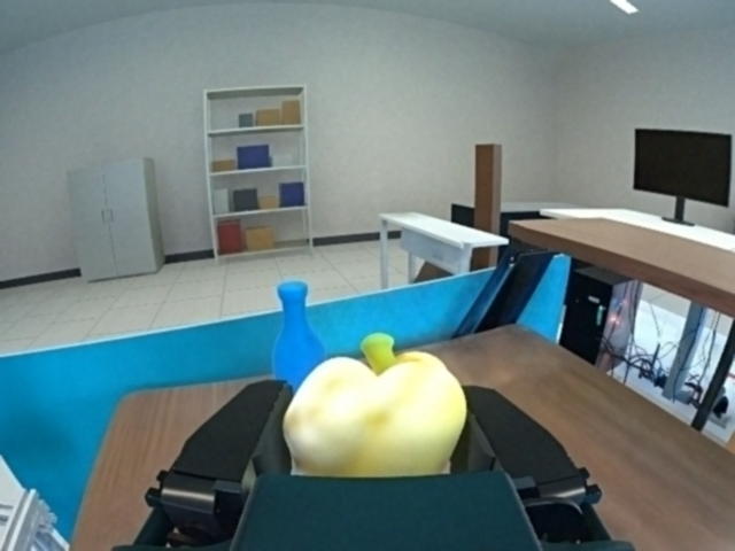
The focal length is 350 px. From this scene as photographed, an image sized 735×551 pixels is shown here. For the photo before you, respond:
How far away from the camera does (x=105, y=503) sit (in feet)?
0.500

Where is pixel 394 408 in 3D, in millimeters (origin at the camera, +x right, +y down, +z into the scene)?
(6, 29, 75)

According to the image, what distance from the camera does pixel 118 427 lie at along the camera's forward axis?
226mm

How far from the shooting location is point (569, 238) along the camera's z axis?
277mm

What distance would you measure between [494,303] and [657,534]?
339mm

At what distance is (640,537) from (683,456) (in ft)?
0.303

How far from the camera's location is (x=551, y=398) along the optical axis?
264mm

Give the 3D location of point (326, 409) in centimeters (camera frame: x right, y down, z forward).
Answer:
(-0.9, 3.0, 7.5)

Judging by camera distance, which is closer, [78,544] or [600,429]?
[78,544]

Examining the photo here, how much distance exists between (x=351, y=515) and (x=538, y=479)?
46 mm

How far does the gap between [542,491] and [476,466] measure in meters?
0.019

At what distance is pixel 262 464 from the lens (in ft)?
0.212

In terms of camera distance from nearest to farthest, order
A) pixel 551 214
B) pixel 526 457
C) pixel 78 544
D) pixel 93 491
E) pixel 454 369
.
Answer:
pixel 526 457 < pixel 78 544 < pixel 93 491 < pixel 454 369 < pixel 551 214

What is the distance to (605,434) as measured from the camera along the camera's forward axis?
21.1cm

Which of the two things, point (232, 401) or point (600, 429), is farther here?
point (600, 429)

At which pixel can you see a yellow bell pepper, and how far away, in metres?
(392,408), 0.075 metres

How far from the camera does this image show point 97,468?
0.586 ft

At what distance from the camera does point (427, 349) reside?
1.187 ft
